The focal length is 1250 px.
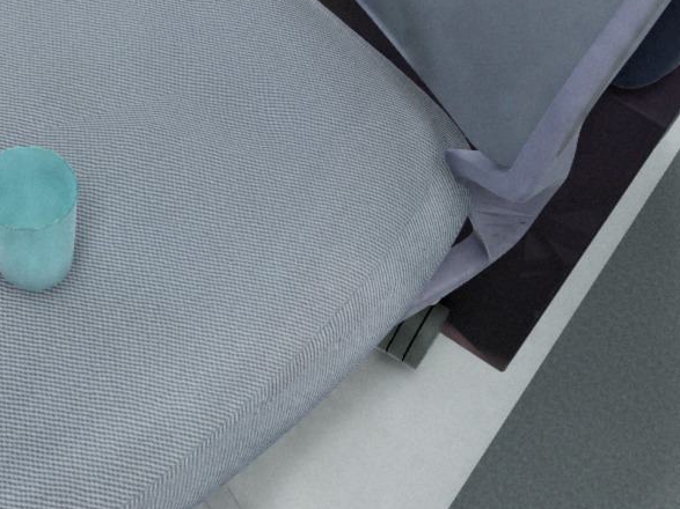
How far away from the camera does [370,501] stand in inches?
43.62

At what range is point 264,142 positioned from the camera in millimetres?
698

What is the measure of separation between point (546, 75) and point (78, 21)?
0.924 ft

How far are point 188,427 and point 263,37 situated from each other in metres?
0.257

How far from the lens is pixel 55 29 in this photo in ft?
2.336

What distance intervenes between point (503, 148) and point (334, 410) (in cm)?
53.8

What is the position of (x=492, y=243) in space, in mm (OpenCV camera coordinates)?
(93, -7, 773)

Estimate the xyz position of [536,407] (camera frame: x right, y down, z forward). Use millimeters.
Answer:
(183, 143, 1187)

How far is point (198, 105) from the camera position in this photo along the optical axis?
70.3 centimetres

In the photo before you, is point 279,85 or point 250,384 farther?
point 279,85

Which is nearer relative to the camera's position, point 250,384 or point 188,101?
point 250,384

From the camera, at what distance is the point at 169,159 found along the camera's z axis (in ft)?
2.228

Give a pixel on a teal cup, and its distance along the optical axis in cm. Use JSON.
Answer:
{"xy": [43, 214], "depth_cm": 62.7}

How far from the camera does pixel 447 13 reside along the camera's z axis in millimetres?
669

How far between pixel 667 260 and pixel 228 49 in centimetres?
71.5

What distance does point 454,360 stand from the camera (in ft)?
3.936

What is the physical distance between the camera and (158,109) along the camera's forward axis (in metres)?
0.696
